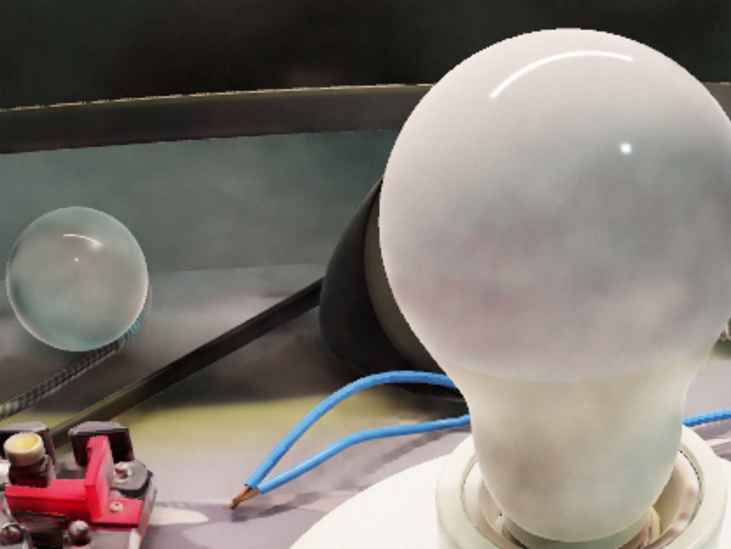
Operator: is the spot at (453, 490) more distant from the lens than the spot at (146, 4)
Answer in JSON.
Robot: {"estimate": false}
Operator: Pick the nearer of the blue wire located at (327, 455) and the spot at (462, 74). Answer in JSON.
Robot: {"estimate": "spot at (462, 74)"}
Operator: Which has the lower depth value, the spot at (705, 404) or the spot at (530, 245)? Answer in JSON.
Robot: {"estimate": "spot at (530, 245)"}
